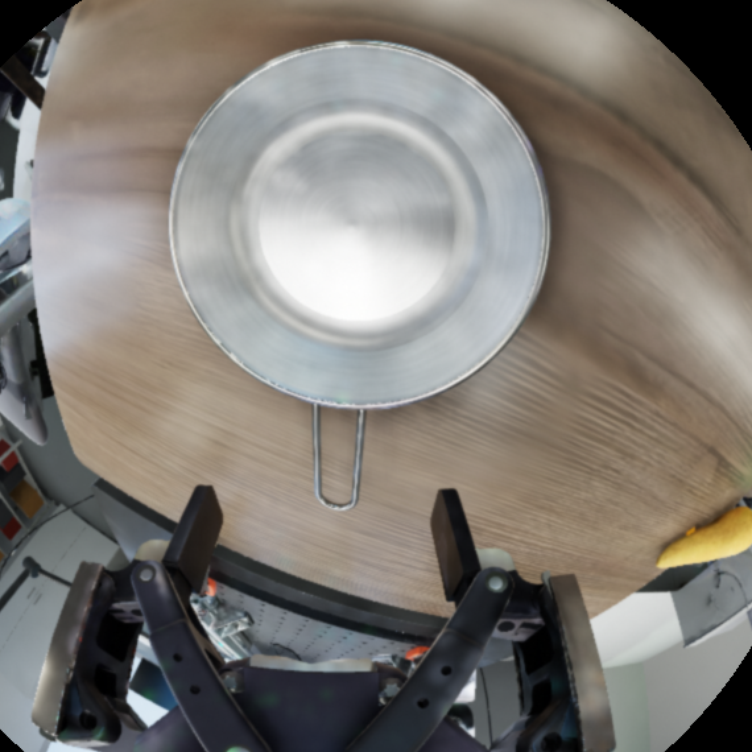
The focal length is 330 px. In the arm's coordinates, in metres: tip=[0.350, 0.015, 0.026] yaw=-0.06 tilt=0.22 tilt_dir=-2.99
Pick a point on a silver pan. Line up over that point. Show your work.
Silver pan: at (387, 199)
Spot straight below the gripper: (350, 422)
Offset right in the image ≈ 0.013 m
Offset up in the image ≈ 0.105 m
Image right, in the arm's axes = (cos(yaw), sin(yaw)) = (cos(-0.06), sin(-0.06)) = (0.998, -0.060)
Image up, in the arm's axes = (-sin(yaw), cos(yaw)) = (0.060, 0.998)
Move = offset right × image right + offset up × image up = 0.013 × (0.998, -0.060) + 0.105 × (0.060, 0.998) = (0.019, 0.104) m
Target = tip + move = (0.350, 0.015) + (0.019, 0.104) = (0.369, 0.119) m
Distance to move = √(0.019² + 0.104²) = 0.106 m
Lined up to begin with (within 0.02 m)? 0.106 ≥ 0.02, so no
